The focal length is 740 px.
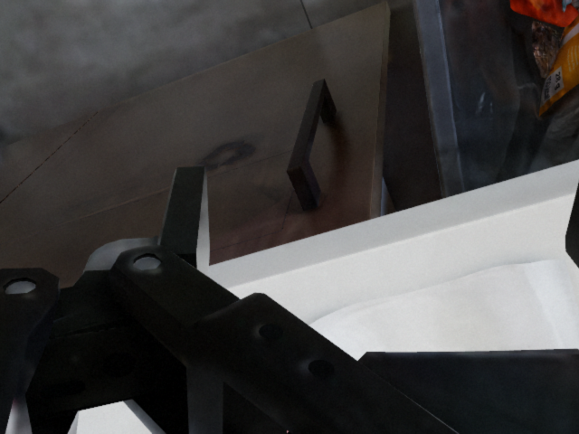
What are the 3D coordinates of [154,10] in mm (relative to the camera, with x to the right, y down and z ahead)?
(-232, -355, 1265)

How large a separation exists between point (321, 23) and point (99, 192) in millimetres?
585

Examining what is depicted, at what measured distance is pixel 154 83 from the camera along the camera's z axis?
1.326 metres

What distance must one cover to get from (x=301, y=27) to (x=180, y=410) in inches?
46.50

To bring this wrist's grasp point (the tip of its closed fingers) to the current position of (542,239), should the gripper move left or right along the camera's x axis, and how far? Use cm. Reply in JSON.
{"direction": "right", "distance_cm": 11.9}

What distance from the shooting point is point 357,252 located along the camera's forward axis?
1.431ft

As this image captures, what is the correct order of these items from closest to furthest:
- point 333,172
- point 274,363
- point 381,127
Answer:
point 274,363 < point 333,172 < point 381,127

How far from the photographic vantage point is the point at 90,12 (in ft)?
4.203

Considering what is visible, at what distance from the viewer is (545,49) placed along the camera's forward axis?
0.845 meters

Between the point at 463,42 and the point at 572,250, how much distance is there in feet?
2.010

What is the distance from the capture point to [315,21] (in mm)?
1237

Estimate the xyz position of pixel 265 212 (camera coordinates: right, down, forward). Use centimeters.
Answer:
(-1.8, -0.3, 57.0)

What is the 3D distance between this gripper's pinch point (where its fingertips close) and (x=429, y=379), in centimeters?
8.1

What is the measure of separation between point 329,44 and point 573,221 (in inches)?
34.31

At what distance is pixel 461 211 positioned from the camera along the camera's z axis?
0.432 meters

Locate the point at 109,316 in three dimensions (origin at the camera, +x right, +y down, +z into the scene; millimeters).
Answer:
(-27, 15, 111)

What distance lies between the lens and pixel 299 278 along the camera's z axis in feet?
1.471

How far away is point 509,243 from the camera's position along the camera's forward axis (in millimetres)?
419

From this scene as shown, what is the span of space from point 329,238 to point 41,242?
0.376 m

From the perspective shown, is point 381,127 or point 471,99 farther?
point 471,99

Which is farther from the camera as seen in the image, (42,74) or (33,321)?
(42,74)

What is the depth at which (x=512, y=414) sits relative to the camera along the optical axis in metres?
0.091

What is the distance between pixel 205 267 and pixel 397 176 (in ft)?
4.000

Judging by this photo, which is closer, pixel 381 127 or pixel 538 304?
pixel 538 304

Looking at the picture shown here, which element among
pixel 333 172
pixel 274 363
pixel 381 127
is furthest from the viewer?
pixel 381 127

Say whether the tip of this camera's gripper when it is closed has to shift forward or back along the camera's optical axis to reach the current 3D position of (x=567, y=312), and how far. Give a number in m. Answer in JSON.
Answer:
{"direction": "forward", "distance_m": 0.259}

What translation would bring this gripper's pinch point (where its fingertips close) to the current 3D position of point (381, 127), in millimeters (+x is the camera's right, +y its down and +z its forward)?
(61, -72, 493)
